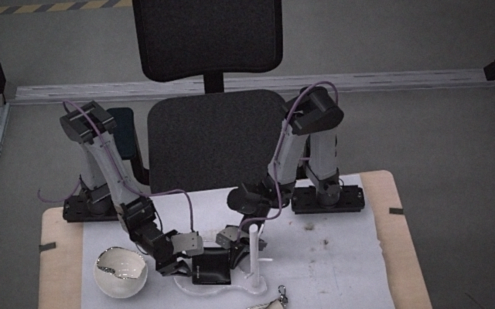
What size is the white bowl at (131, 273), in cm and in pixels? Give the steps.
Real size ≈ 13.3 cm
Edge pixels: (94, 266), (145, 279)
Apparent size = √((145 − 94)² + (279 − 266)²) = 53 px
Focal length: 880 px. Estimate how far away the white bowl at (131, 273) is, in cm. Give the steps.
Depth = focal length × real size / apparent size = 880 × 13.3 / 53 = 220.8 cm
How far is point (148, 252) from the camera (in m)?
2.094
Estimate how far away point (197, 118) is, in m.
2.939
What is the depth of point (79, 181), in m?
2.287
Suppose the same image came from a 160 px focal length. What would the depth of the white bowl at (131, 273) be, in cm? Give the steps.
Depth = focal length × real size / apparent size = 160 × 13.3 / 53 = 40.2 cm
